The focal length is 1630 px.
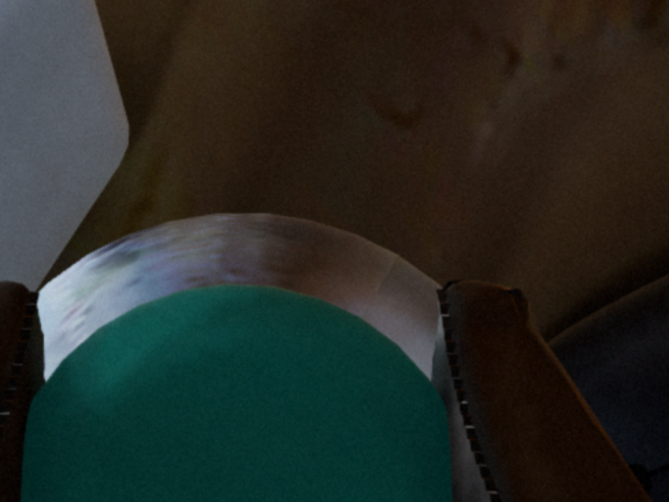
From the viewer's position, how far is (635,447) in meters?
0.286

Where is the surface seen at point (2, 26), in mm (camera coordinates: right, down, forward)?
(-36, -24, 173)

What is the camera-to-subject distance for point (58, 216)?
273mm

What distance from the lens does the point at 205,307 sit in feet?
0.300

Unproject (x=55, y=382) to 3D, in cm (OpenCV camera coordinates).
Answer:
(-1.6, 0.7, 9.1)

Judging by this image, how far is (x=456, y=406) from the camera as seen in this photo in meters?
0.089

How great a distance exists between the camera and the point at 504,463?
0.266 ft

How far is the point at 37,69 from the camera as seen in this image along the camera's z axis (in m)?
0.199

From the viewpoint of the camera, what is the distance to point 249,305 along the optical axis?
9.2cm

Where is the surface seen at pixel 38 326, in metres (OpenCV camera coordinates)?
(-0.018, 0.005, 0.098)

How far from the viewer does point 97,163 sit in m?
0.278

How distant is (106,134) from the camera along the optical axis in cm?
26.9
